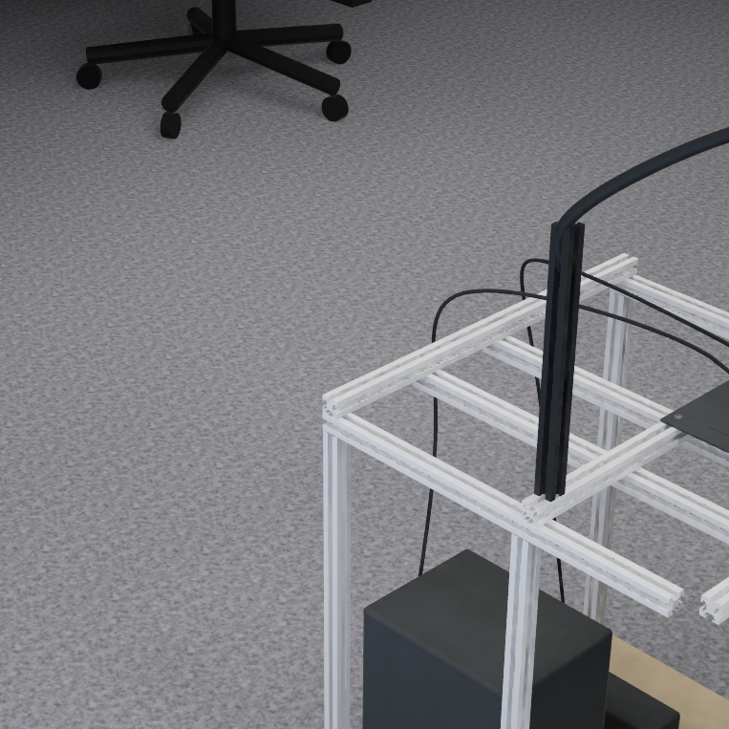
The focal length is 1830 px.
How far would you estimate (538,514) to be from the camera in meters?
1.60

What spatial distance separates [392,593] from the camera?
1.90m

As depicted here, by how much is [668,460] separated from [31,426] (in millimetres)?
991

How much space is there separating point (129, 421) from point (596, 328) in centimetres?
83.9

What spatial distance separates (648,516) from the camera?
266.6 centimetres

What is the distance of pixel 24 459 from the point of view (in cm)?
279.1

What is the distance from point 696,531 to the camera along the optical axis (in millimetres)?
2632

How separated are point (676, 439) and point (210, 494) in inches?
44.12

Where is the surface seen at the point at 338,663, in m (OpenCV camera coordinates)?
(-0.027, 0.312, 1.909)

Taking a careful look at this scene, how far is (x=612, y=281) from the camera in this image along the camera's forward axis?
2.02 m

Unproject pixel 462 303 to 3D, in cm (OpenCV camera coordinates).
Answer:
(17.5, -10.8, 325.8)

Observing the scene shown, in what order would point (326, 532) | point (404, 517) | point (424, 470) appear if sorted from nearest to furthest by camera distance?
point (424, 470)
point (326, 532)
point (404, 517)

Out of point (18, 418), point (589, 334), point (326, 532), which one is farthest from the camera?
point (589, 334)

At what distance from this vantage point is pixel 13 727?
2245mm

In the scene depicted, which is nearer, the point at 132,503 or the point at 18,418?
the point at 132,503

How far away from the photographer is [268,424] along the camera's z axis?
2.88 metres

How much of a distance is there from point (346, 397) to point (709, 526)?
14.46 inches

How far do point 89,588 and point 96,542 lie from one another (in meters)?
0.11

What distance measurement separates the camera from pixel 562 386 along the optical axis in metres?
1.55

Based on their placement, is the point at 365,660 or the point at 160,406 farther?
the point at 160,406

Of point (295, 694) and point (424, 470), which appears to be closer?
point (424, 470)

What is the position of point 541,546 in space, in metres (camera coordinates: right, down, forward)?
(0.155, 0.160, 1.609)

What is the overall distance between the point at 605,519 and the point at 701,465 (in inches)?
25.24
